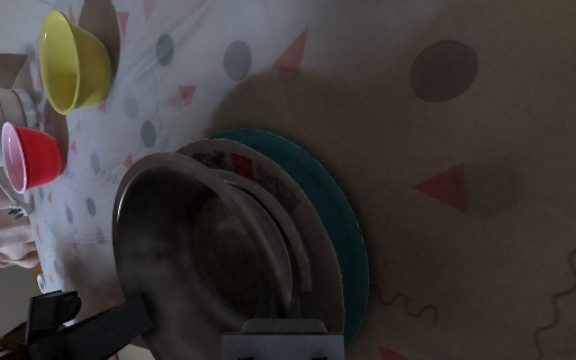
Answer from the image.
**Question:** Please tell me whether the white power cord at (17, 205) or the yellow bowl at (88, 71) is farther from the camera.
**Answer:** the white power cord

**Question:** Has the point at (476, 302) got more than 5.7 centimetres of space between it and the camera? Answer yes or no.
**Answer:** yes

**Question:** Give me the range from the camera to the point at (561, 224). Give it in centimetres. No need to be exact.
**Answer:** 11 centimetres

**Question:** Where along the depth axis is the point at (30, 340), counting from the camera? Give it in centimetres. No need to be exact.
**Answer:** 19 centimetres

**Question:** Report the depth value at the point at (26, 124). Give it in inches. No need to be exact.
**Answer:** 18 inches

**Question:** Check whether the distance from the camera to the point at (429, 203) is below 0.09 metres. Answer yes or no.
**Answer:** no

